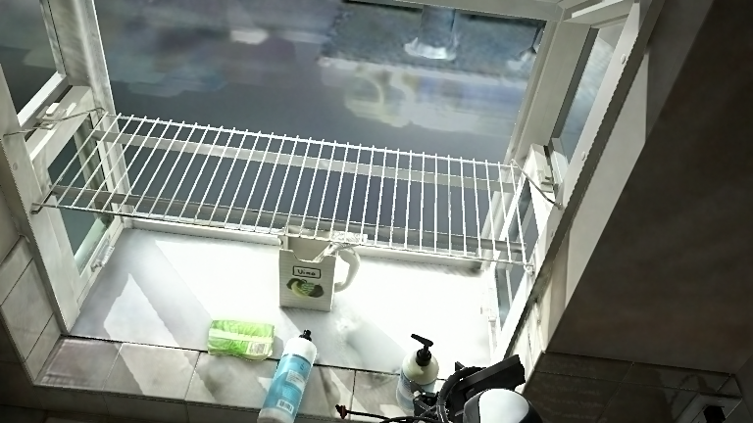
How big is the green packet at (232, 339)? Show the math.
True span ≈ 12.8 cm
Endpoints: (209, 337), (272, 343)
Span in pixels = sqrt((272 - 209)^2 + (343 - 337)^2) = 63 px
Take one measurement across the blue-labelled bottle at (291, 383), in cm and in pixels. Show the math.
True span ≈ 6.0 cm
Endpoints: (273, 378), (304, 388)
Span in pixels = sqrt((304 - 273)^2 + (388 - 378)^2) = 33 px
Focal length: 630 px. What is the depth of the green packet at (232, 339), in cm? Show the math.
Depth = focal length * true span / span in pixels = 630 * 12.8 / 63 = 128.0 cm
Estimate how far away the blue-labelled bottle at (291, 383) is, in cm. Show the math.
Depth = focal length * true span / span in pixels = 630 * 6.0 / 33 = 114.5 cm
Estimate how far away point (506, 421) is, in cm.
76.0
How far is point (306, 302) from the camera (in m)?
1.32
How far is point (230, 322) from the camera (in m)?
1.28
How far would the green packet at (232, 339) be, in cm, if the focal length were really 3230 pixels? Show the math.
Depth = focal length * true span / span in pixels = 3230 * 12.8 / 63 = 656.3 cm
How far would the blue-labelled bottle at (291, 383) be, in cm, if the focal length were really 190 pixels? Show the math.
Depth = focal length * true span / span in pixels = 190 * 6.0 / 33 = 34.5 cm
